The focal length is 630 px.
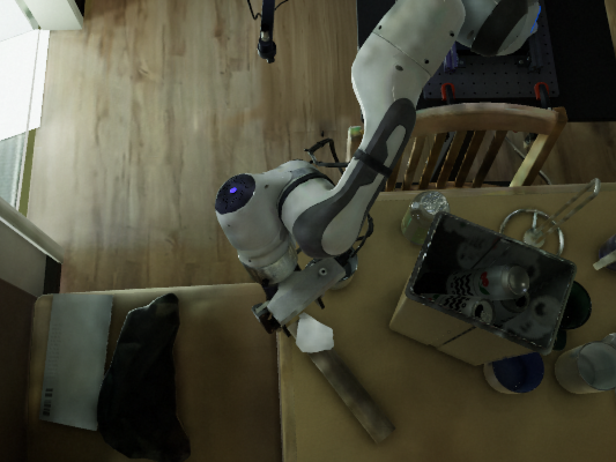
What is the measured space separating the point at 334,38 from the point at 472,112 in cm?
120.9

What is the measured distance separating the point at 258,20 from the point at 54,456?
170.1 centimetres

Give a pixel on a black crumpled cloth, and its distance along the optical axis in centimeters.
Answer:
[134, 426], 143.9 centimeters

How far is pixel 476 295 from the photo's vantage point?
3.485 ft

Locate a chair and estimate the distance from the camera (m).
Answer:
[437, 121], 1.338 m

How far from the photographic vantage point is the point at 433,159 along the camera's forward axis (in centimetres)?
147.9

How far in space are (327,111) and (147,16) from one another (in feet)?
2.650

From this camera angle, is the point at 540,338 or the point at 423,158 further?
the point at 423,158

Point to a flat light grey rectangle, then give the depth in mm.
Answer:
[82, 326], 1554 mm

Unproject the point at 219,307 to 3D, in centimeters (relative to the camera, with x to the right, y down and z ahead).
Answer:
(-22.5, 19.4, 158.2)

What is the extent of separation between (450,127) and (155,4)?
1.559m

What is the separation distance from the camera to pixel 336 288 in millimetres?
1284

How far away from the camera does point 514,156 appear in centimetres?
226.0

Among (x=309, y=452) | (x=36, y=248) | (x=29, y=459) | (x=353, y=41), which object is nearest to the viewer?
(x=309, y=452)

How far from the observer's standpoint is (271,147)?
7.405 feet

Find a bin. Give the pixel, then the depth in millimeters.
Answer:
(433, 319), 1035 millimeters

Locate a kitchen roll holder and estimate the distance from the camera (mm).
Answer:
(536,237), 1335 mm

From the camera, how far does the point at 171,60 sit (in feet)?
7.760

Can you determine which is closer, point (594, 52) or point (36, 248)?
point (594, 52)

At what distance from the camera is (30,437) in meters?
1.494

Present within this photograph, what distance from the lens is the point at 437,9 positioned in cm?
86.1

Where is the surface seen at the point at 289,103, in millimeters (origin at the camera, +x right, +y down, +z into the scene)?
(-68, -471, 2315)
